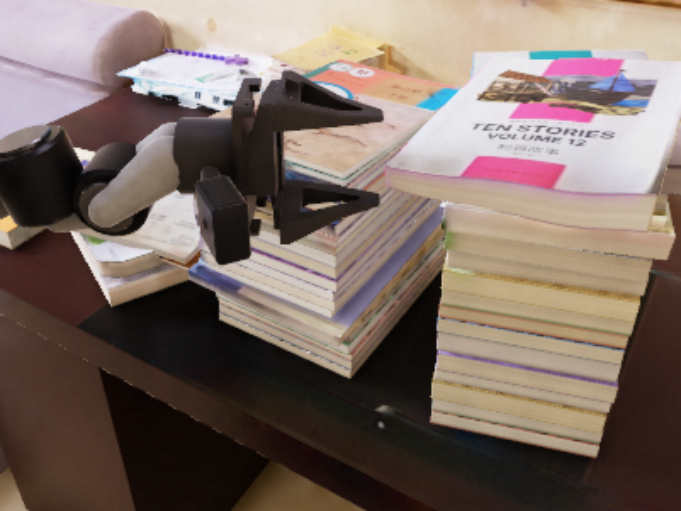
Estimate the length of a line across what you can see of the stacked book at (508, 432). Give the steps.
Actual size ~ 15.5 cm
Edge pixels: (431, 417), (597, 451)
Size in the image = sqrt((597 - 431)**2 + (451 - 417)**2) = 169 px
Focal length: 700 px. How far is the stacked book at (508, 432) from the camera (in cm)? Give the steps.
Depth = focal length * actual size / size in the image = 700 * 15.5 / 169 = 64.2 cm
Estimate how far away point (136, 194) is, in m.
0.489
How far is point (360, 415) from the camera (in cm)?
70.7
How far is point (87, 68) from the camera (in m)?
1.555
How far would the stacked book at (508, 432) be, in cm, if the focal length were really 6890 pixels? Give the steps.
Depth = focal length * actual size / size in the image = 6890 * 15.5 / 169 = 631.9 cm
